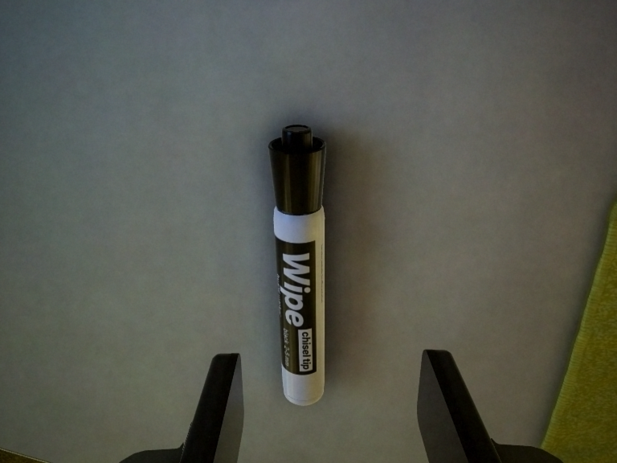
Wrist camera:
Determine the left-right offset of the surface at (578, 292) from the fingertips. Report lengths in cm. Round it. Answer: Close to 11 cm to the right.
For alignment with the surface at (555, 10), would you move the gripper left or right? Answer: It's right for the surface at (555, 10).
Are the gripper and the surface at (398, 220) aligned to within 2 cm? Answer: No.
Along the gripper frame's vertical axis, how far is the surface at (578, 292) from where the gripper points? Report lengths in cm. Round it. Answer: The gripper's vertical error to the surface at (578, 292), expressed in its own frame, is 2 cm down.
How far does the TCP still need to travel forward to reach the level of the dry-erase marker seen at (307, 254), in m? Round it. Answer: 0.06 m in the pointing direction.
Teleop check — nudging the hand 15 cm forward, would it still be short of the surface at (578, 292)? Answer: No.
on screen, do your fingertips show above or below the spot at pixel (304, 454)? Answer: The fingertips appear above the spot at pixel (304, 454) in the frame.
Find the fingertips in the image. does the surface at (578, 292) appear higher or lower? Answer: In the image, the surface at (578, 292) appears higher than the fingertips.
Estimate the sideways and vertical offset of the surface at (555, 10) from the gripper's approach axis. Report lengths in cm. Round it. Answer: You'd move 7 cm to the right and 9 cm up.
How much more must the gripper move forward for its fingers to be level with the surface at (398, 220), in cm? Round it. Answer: 8 cm more.
